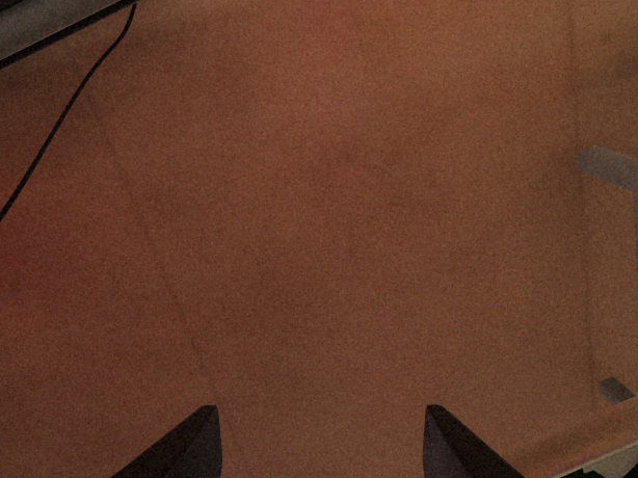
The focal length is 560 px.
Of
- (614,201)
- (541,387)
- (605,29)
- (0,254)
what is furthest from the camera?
(541,387)

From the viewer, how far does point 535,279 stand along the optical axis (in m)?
1.16

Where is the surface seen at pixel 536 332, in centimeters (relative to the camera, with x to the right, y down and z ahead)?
(47.0, 20.1, 120.9)

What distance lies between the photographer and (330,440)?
46.95 inches

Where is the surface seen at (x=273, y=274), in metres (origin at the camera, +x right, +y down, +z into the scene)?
(-0.082, 0.065, 1.020)

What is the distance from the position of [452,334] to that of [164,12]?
802 mm

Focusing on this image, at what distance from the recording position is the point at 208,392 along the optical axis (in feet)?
3.55

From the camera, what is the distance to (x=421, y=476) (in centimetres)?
129.2

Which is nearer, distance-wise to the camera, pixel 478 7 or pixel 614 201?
pixel 478 7

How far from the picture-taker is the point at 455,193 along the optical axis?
104.2 cm

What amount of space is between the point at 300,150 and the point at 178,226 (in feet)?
0.80

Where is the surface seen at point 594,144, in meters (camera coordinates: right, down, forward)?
(0.527, -0.180, 1.069)

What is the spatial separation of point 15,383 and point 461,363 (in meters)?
0.86

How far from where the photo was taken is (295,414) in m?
1.15

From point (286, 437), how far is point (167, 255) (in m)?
0.47

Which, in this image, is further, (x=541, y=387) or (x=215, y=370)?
(x=541, y=387)

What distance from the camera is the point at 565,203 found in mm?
1104

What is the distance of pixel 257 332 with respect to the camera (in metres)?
1.06

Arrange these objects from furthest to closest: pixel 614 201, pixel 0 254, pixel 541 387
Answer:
pixel 541 387 > pixel 614 201 > pixel 0 254

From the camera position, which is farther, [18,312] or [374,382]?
[374,382]

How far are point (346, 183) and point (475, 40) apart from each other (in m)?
0.32

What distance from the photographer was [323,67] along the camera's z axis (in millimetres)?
904

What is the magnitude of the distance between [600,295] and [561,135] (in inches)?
15.30
